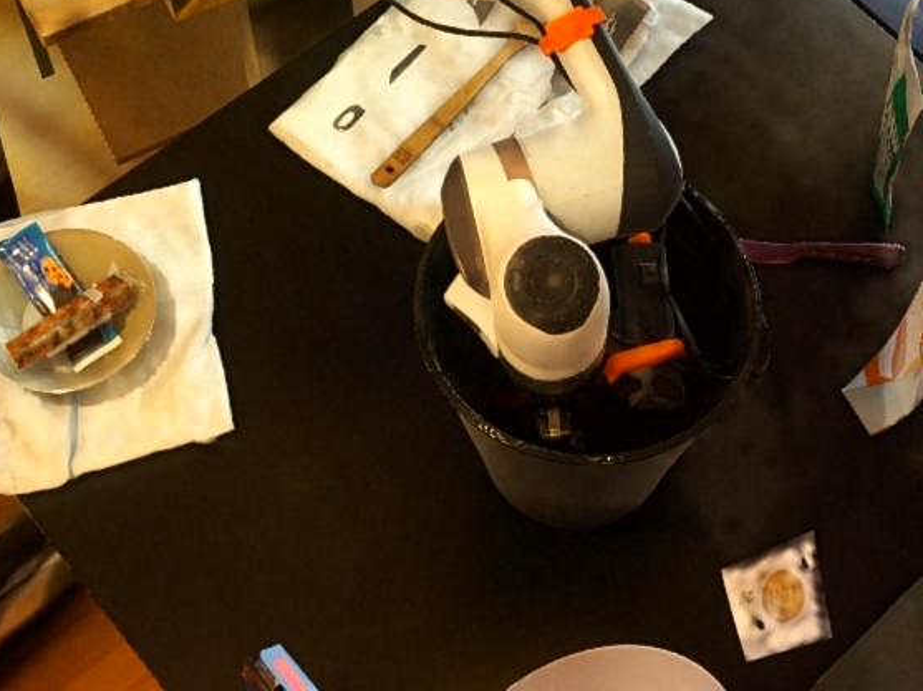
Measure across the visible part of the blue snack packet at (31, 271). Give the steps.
True size ≈ 4.3 cm
Edges: (16, 281), (56, 255)
Size in the image = √((56 - 16)² + (281 - 255)²) = 48 px
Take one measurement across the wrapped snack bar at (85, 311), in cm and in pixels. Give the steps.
True size ≈ 14.8 cm
Edges: (1, 364), (142, 277)
Size in the image = √((142 - 1)² + (364 - 277)²) = 166 px
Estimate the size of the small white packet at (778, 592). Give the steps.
True size ≈ 8.6 cm
Edges: (766, 550), (794, 647)
Size in the image = √((794 - 766)² + (647 - 550)²) = 101 px
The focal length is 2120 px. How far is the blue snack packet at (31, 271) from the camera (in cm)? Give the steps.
Distance from the camera = focal length × true size / size in the image = 2120 × 4.3 / 48 = 189.9 cm
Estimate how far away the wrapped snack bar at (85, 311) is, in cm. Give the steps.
Distance from the camera = focal length × true size / size in the image = 2120 × 14.8 / 166 = 189.0 cm
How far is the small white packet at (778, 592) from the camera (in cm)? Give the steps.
Distance from the camera = focal length × true size / size in the image = 2120 × 8.6 / 101 = 180.5 cm
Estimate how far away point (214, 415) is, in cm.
192.0
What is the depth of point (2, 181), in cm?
206.1
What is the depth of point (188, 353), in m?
1.940
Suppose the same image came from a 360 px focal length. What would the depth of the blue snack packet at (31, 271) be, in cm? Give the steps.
Distance from the camera = focal length × true size / size in the image = 360 × 4.3 / 48 = 32.2 cm
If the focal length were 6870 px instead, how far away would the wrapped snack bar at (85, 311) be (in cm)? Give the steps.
Distance from the camera = focal length × true size / size in the image = 6870 × 14.8 / 166 = 612.5 cm
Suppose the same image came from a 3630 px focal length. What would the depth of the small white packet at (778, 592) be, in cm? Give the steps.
Distance from the camera = focal length × true size / size in the image = 3630 × 8.6 / 101 = 309.1 cm
